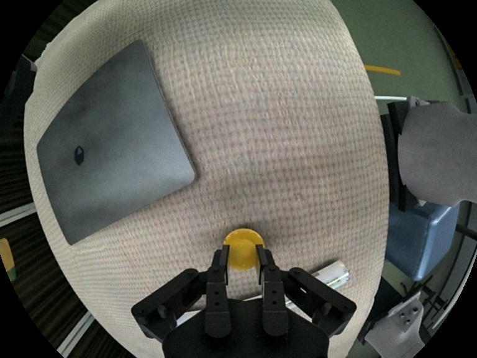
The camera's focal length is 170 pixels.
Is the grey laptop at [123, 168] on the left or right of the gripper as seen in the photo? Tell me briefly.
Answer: left
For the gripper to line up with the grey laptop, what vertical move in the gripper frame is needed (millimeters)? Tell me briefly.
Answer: Go 83 mm up.
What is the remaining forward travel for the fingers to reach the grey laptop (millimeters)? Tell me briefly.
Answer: About 26 mm, forward only.
